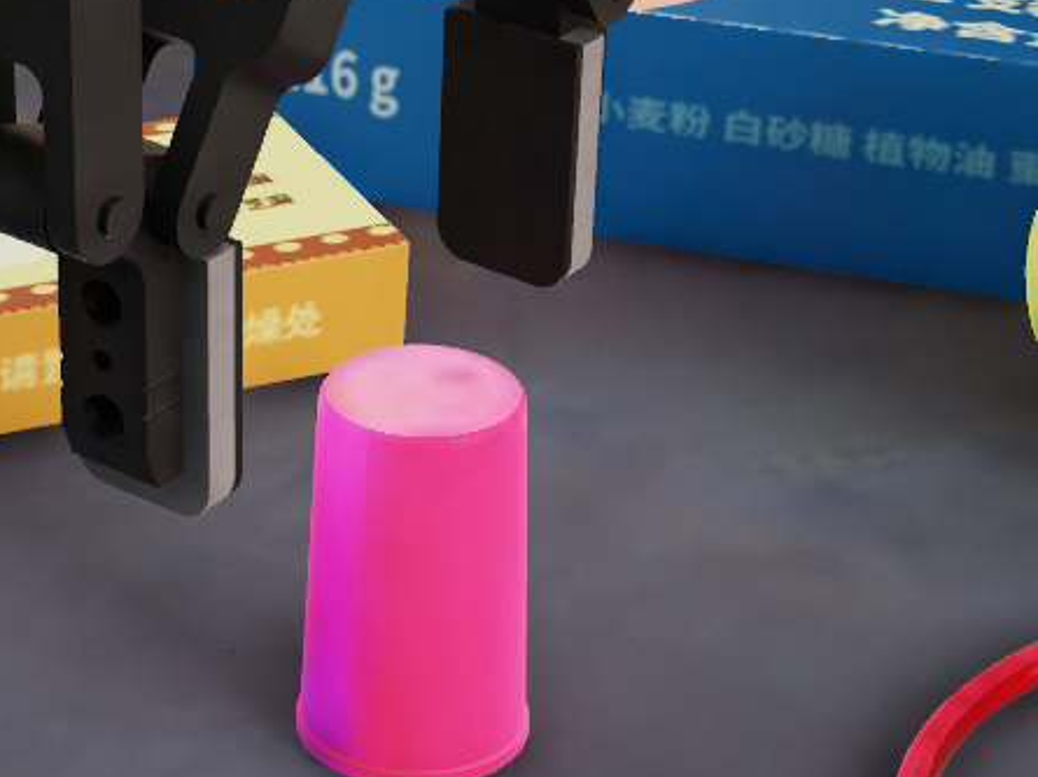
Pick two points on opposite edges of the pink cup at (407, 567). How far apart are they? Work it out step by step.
Real size ≈ 3.0 cm
Endpoints: (308, 567), (527, 567)
Size in pixels = 527 − 308 = 219 px
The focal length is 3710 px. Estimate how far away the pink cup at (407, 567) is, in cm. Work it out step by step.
Depth = focal length × real size ÷ size in pixels = 3710 × 3.0 ÷ 219 = 50.8 cm
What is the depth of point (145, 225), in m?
0.44
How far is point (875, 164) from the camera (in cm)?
65.0
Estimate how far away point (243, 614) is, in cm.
55.5
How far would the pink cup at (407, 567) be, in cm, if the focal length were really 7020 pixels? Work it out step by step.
Depth = focal length × real size ÷ size in pixels = 7020 × 3.0 ÷ 219 = 96.2 cm
